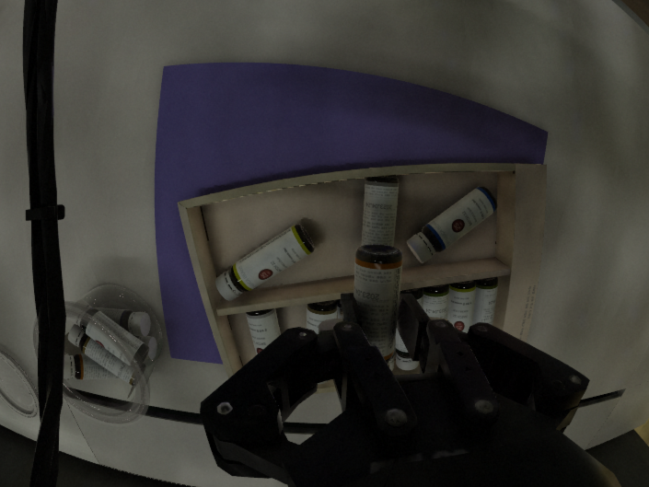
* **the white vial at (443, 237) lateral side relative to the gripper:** right
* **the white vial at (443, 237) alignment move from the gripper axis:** 6.2 cm to the right; 2.9 cm up
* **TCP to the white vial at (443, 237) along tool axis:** 5.8 cm
